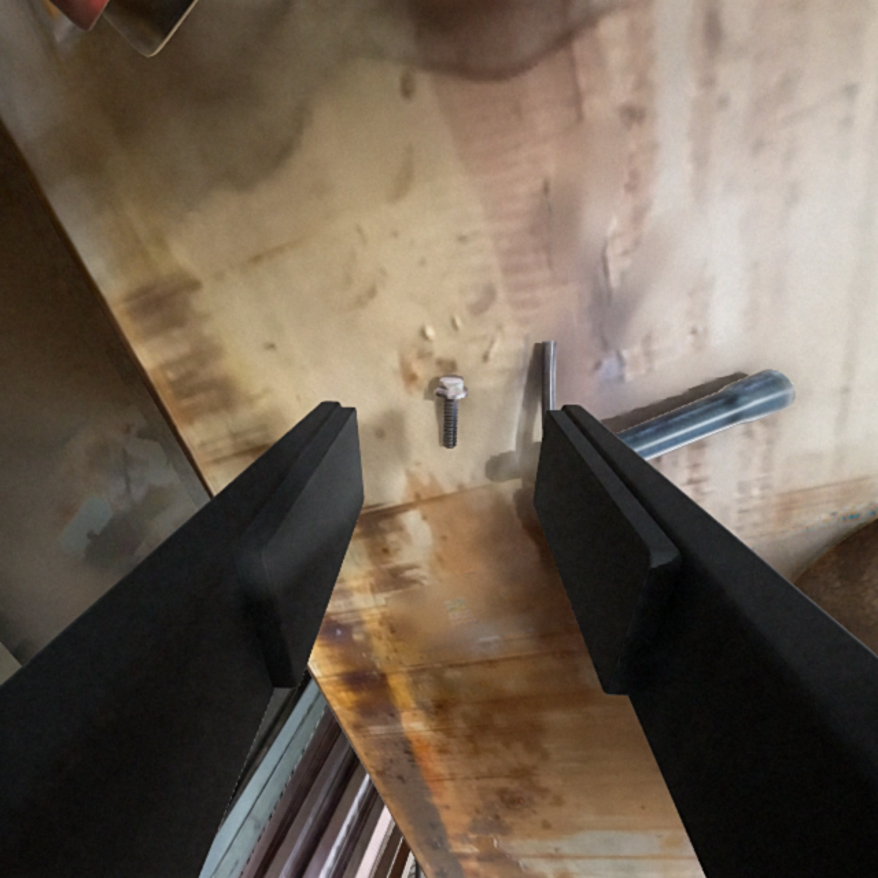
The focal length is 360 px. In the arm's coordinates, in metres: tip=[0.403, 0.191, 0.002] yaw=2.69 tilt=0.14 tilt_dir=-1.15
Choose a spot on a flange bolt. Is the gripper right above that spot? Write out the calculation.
Flange bolt: at (450, 390)
Spot straight below the gripper: (464, 395)
Gap right in the picture ≈ -0.005 m
Gap up in the picture ≈ 0.002 m
Picture right, in the arm's axes = (cos(yaw), sin(yaw)) = (cos(2.69), sin(2.69)) = (-0.900, 0.436)
Picture up, in the arm's axes = (-sin(yaw), cos(yaw)) = (-0.436, -0.900)
Move = gap right × picture right + gap up × picture up = -0.005 × (-0.900, 0.436) + 0.002 × (-0.436, -0.900) = (0.004, -0.004) m
New position = tip + move = (0.403, 0.191) + (0.004, -0.004) = (0.407, 0.187) m
Distance to move = √(0.004² + (-0.004)²) = 0.006 m
Lined up (within 0.02 m)? 0.006 < 0.02, so yes
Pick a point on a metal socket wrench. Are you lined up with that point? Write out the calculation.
Metal socket wrench: at (762, 404)
Spot straight below the gripper: (464, 395)
Gap right in the picture ≈ 0.092 m
Gap up in the picture ≈ 0.002 m
Picture right, in the arm's axes = (cos(yaw), sin(yaw)) = (cos(2.69), sin(2.69)) = (-0.900, 0.436)
Picture up, in the arm's axes = (-sin(yaw), cos(yaw)) = (-0.436, -0.900)
Move = gap right × picture right + gap up × picture up = 0.092 × (-0.900, 0.436) + 0.002 × (-0.436, -0.900) = (-0.084, 0.038) m
New position = tip + move = (0.403, 0.191) + (-0.084, 0.038) = (0.319, 0.229) m
Distance to move = √((-0.084)² + 0.038²) = 0.092 m
Lined up (within 0.02 m)? 0.092 ≥ 0.02, so no
